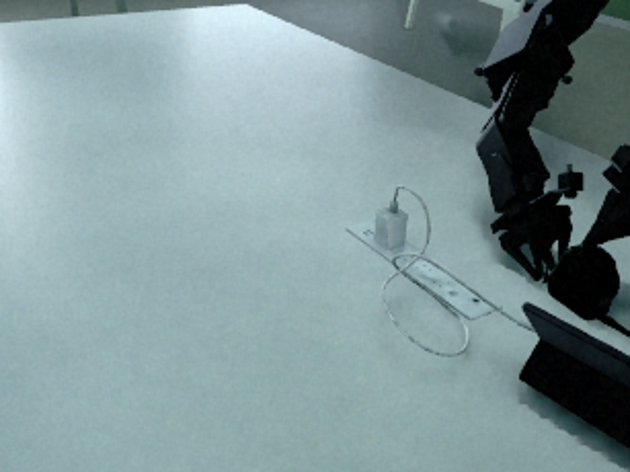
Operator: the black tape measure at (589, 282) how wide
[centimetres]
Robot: About 9.3 cm.
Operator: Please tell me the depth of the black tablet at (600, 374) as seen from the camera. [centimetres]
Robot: About 76.1 cm.
